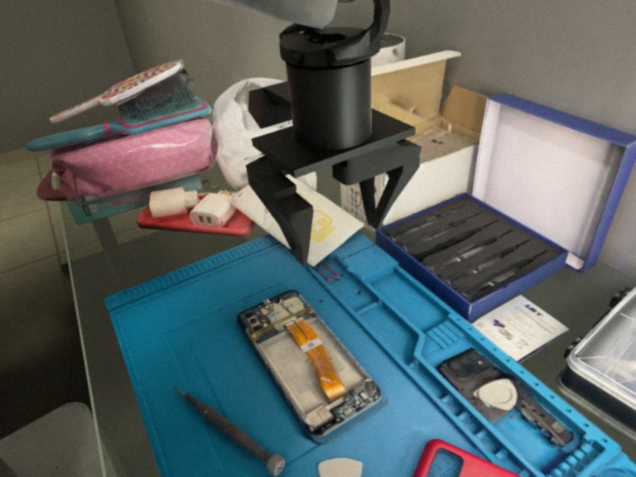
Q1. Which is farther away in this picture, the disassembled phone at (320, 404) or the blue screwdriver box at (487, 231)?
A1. That would be the blue screwdriver box.

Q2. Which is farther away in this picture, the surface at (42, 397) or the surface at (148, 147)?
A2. That would be the surface at (42, 397).

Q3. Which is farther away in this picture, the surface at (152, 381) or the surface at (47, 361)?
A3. That would be the surface at (47, 361).

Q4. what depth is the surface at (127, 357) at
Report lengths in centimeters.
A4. The camera is 44.6 cm from the surface at (127, 357).

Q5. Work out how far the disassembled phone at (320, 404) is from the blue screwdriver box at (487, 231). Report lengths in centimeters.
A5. I'd say 30.2 cm.

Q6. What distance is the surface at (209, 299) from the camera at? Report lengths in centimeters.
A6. Close to 50.8 cm.

